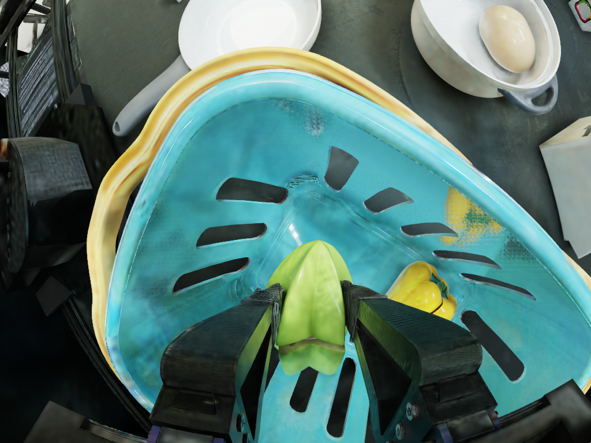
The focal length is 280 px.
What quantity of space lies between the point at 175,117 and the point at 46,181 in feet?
0.571

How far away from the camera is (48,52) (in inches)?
9.33

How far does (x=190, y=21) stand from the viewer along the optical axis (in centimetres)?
17.7

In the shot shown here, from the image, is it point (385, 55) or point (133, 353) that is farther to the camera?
point (385, 55)

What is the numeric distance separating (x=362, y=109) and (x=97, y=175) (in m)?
0.239

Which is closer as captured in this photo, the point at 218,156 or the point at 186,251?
the point at 218,156

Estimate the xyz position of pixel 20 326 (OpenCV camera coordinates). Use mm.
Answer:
(-399, 152, 234)

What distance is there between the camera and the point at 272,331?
0.109 metres

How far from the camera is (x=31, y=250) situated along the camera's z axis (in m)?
0.151

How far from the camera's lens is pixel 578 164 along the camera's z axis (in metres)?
0.120

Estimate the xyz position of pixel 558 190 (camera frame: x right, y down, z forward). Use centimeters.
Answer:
(22.0, -2.6, 15.4)

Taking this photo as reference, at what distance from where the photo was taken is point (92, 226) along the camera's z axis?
100 millimetres

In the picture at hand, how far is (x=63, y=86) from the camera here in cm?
21.6

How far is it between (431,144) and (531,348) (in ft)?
0.521

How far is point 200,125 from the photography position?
0.084 metres

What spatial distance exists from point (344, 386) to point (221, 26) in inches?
13.79

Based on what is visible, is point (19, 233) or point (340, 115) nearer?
point (340, 115)
